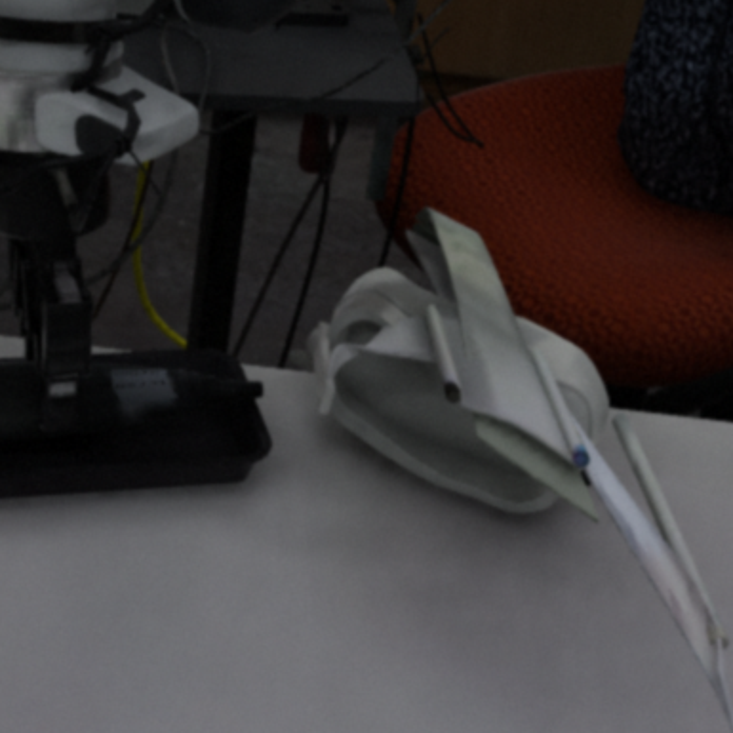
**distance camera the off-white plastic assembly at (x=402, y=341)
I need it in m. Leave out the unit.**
1.30

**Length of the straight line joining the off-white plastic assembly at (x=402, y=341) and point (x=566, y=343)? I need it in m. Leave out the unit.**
0.10

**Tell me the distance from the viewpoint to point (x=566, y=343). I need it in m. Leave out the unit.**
1.33

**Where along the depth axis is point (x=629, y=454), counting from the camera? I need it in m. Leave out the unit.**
1.30

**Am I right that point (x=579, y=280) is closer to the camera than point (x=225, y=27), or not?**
no

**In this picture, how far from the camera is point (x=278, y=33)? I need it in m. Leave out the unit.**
1.88

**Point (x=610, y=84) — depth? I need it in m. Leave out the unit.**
2.48

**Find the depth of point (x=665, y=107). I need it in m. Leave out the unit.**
2.27

